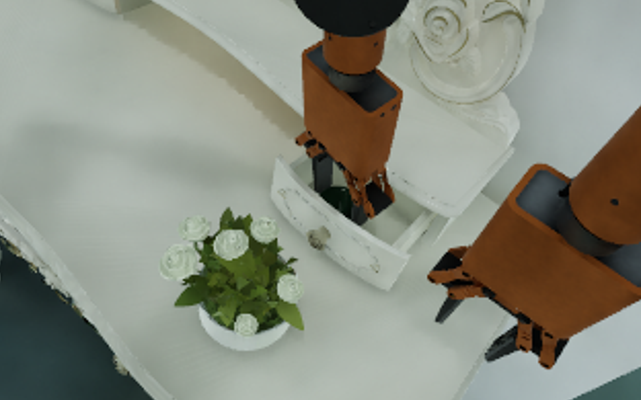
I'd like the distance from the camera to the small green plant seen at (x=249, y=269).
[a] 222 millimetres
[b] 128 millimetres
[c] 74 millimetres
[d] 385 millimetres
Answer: [d] 385 millimetres
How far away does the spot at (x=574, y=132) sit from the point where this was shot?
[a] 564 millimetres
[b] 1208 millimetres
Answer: [a] 564 millimetres
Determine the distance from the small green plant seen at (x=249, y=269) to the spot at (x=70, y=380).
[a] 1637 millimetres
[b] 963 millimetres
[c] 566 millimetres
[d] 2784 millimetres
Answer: [b] 963 millimetres
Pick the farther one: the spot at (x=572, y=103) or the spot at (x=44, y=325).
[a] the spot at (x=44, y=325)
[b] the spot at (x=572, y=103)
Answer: [a] the spot at (x=44, y=325)
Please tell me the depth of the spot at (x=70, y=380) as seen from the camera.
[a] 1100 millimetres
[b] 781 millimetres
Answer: [a] 1100 millimetres
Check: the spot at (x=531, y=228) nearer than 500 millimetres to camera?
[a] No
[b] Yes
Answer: [b] Yes
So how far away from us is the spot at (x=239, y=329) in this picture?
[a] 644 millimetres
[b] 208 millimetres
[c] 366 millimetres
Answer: [c] 366 millimetres
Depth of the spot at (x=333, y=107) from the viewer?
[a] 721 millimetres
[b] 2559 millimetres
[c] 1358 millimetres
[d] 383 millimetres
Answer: [d] 383 millimetres
